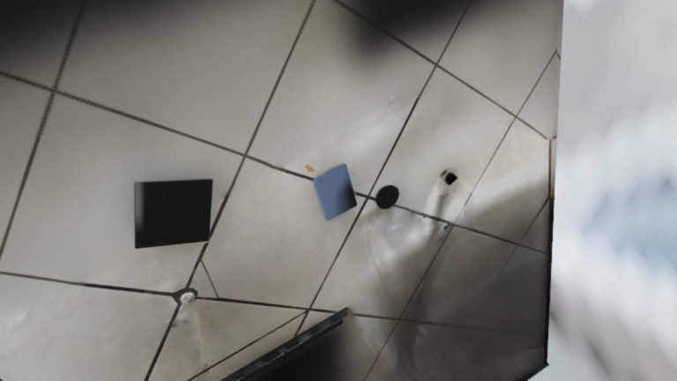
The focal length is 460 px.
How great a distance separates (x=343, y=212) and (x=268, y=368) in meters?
0.436

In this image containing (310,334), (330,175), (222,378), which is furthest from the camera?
(310,334)

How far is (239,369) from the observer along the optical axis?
1.069 meters

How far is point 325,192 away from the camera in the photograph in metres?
0.961

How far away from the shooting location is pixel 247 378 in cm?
109.4

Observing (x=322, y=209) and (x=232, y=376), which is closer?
(x=322, y=209)

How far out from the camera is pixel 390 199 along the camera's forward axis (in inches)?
41.55

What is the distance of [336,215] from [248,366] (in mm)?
420

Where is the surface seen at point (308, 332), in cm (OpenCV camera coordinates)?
(-7.4, 34.5, 112.0)

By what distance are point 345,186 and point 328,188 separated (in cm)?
4.0

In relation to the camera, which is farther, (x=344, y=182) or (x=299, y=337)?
(x=299, y=337)

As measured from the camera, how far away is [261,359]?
108.7 centimetres

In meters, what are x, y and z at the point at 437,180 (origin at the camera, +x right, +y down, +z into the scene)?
(0.237, -0.024, 1.101)

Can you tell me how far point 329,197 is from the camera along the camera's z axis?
970 mm

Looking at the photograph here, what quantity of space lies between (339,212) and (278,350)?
14.86 inches

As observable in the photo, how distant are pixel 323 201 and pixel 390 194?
16.8 cm

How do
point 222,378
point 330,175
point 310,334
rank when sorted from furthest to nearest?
point 310,334
point 222,378
point 330,175

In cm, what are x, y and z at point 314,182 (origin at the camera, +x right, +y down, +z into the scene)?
(-4.9, -1.7, 93.6)

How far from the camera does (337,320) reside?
115.0cm

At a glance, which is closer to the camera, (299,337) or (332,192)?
(332,192)

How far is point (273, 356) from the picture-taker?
3.613 ft

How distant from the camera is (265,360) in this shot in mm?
1094

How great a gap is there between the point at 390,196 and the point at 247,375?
540 mm
